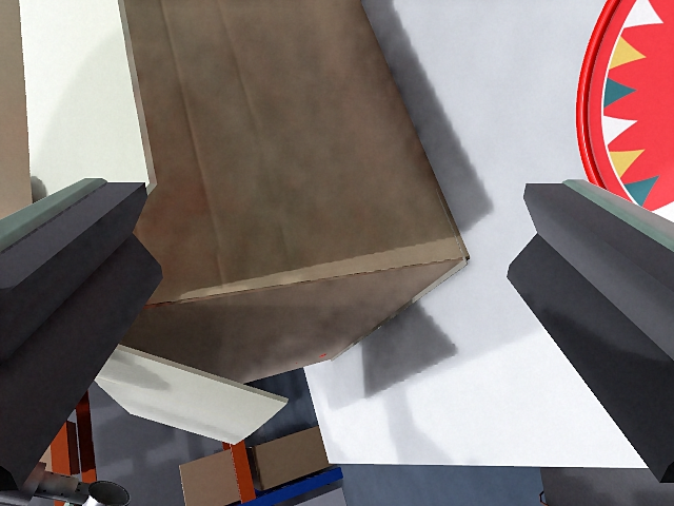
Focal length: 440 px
[request] Depth of the spot at pixel (193, 212) from the viewer (inches)? Return JSON.
[reply] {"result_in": 18.6}
[request] Which of the spot at pixel (647, 78) and the spot at pixel (383, 214) is at the greater distance from the camera? Return JSON.
[reply] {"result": "spot at pixel (383, 214)"}
[request] From this vantage point, how far off is the spot at pixel (413, 172) (inches)? Return JSON.
[reply] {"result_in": 23.7}
[request] Looking at this photo, what's the depth of the spot at pixel (3, 164) (inches)? Return JSON.
[reply] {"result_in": 32.6}
